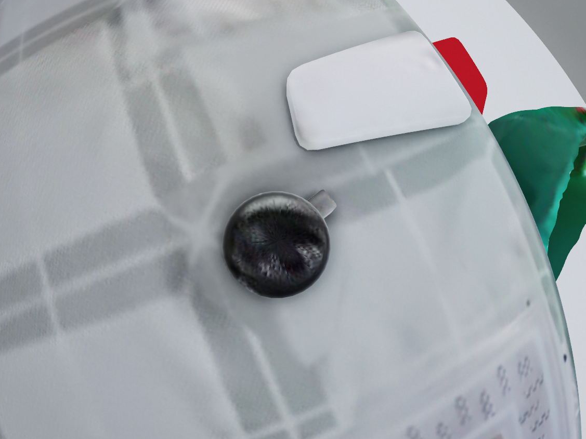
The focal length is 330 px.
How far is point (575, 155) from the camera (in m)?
0.276
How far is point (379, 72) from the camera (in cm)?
21.2
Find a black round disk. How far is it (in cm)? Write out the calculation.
Pixel: (257, 235)
Edges: (222, 243), (330, 243)
Apparent size = 330 - 222 = 108 px
Actual size ≈ 6.1 cm
Depth = focal length * actual size / apparent size = 330 * 6.1 / 108 = 18.6 cm
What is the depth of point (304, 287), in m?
0.180
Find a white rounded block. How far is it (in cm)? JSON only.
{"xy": [390, 67], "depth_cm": 21.3}
